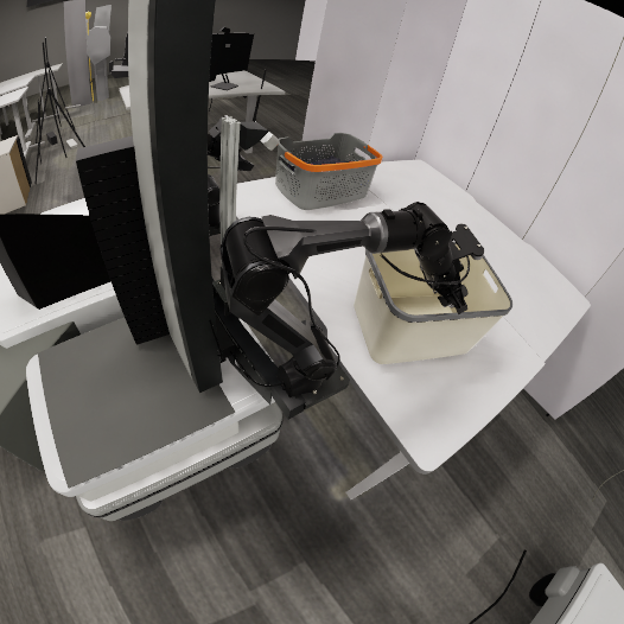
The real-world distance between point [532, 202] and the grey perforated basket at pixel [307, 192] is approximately 104 centimeters.
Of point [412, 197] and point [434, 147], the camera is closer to point [412, 197].
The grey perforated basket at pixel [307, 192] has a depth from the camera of 115 centimeters.
